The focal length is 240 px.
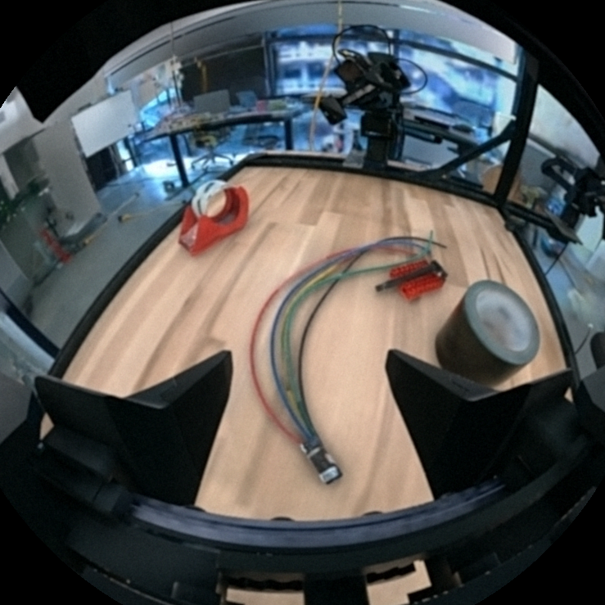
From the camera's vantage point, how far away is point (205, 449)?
0.227ft

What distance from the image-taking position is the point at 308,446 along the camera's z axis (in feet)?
0.60

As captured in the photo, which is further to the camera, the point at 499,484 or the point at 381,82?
the point at 381,82

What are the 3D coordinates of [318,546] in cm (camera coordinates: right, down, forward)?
(0.3, 4.5, 2.9)

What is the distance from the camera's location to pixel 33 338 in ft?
2.05

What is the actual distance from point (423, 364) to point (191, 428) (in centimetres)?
8.4

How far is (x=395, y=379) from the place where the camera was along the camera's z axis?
9.6cm

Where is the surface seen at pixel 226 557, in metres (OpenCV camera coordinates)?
(-0.010, 0.035, 0.019)

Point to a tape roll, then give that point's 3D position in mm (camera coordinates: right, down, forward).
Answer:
[228,220], at (-135, -150, 415)

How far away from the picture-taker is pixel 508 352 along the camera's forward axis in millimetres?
159

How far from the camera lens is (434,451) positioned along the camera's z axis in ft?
0.21

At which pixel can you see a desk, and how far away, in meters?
(275, 115), 1.403 meters

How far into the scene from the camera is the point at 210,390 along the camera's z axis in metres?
0.08

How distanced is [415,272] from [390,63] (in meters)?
0.36

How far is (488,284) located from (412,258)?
0.14m

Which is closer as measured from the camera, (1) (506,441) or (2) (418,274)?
(1) (506,441)

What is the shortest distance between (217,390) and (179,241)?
0.38 meters

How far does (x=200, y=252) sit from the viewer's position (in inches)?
14.60

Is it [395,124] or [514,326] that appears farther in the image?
[395,124]
